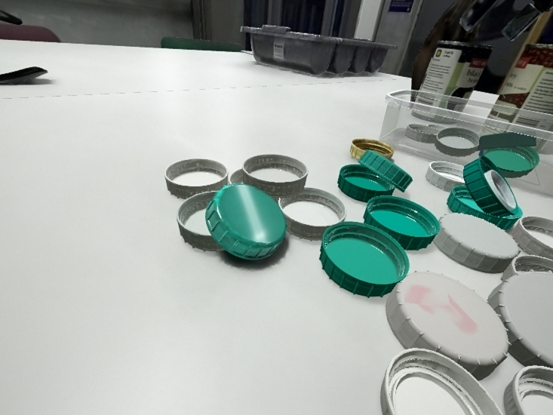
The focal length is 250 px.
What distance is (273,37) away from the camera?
755 mm

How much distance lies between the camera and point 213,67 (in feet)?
2.243

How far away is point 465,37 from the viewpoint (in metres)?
0.407

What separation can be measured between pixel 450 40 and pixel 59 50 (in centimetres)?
90.2

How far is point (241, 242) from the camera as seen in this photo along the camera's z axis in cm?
10.9

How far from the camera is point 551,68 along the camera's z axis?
27.0 centimetres

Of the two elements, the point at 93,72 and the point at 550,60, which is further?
the point at 93,72

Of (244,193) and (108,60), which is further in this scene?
(108,60)

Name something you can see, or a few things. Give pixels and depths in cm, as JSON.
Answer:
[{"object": "grey cutlery tray", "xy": [357, 53], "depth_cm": 84.3}, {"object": "green round cap", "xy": [250, 238], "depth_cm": 11.1}, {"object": "white cap", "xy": [415, 321], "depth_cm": 8.9}]

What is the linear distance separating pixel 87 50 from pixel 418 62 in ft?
2.829

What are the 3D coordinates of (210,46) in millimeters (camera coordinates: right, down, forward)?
(-345, -836, 1320)

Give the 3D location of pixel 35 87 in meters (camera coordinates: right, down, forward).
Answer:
(-0.321, -0.160, 0.343)

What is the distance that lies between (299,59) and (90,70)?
0.511 meters

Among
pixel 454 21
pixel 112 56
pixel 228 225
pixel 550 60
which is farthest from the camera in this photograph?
pixel 112 56

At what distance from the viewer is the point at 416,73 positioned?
16.97 inches

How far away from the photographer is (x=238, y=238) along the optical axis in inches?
4.28

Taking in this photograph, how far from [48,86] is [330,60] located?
2.250 ft

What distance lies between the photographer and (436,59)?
369 mm
